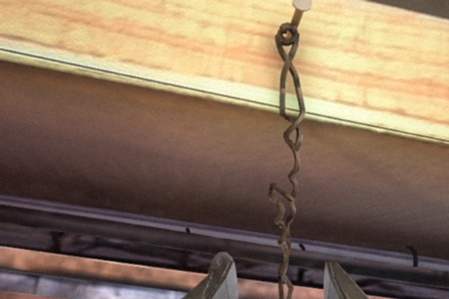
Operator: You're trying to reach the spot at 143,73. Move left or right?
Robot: Left.
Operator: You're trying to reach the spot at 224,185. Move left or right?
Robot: Left.
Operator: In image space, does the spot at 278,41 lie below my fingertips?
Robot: No.
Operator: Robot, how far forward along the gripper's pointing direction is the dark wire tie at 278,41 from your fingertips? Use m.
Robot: Approx. 0.054m.
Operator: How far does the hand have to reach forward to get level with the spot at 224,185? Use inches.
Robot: Approx. 5.0in.
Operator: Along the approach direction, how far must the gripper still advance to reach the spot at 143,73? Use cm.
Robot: Approx. 4.2cm.
